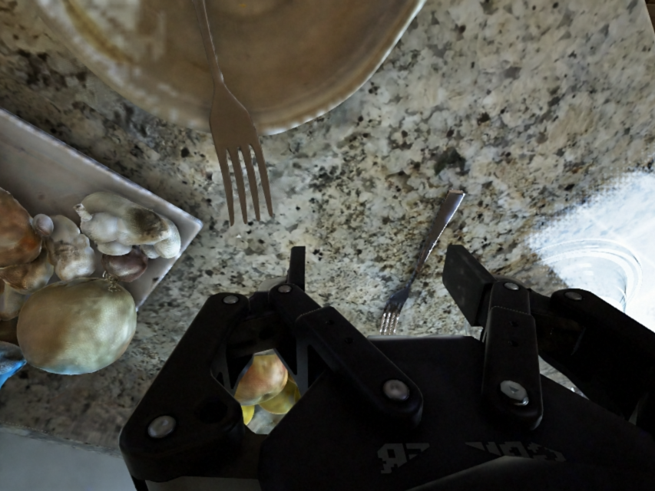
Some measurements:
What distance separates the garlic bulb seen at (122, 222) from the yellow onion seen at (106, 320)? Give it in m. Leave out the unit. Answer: 0.094
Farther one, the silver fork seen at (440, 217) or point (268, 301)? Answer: silver fork seen at (440, 217)
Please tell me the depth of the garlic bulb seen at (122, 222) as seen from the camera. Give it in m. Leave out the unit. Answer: 0.256
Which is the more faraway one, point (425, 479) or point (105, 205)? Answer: point (105, 205)
